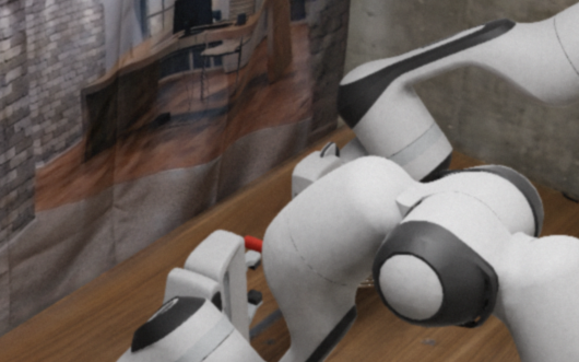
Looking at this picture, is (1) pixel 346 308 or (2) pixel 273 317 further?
(2) pixel 273 317

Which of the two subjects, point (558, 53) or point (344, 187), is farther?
point (558, 53)

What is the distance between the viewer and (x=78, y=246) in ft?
8.46

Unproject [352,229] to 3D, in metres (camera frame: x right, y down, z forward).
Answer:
(0.061, 0.047, 1.678)

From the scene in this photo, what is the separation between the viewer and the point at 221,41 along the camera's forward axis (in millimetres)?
2646

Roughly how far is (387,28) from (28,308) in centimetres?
83.9

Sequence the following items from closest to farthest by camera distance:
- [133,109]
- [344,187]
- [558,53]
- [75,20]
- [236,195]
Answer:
[344,187], [558,53], [75,20], [133,109], [236,195]

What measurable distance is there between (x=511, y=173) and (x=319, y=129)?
1.27 m

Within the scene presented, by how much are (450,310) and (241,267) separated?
0.52 metres

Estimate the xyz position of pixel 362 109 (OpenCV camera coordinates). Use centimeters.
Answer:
(9.3, -9.1, 221.1)

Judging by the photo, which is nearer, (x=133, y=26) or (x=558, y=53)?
(x=558, y=53)

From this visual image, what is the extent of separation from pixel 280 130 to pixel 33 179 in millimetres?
567

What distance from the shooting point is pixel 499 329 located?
99.43 inches

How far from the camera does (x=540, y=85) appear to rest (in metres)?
2.13

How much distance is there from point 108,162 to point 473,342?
0.60m

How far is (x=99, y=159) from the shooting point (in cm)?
253.7

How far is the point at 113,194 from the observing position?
2.61 meters

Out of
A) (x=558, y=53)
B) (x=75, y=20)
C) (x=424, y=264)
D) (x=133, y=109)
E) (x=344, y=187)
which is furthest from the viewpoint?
(x=133, y=109)

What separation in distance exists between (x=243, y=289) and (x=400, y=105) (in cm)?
33.0

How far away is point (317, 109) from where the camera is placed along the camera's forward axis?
115.30 inches

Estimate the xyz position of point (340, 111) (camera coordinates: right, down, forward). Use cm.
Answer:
(6.6, -9.1, 223.2)

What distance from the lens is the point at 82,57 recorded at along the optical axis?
242.7 cm

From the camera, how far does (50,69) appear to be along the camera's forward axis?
2399 mm
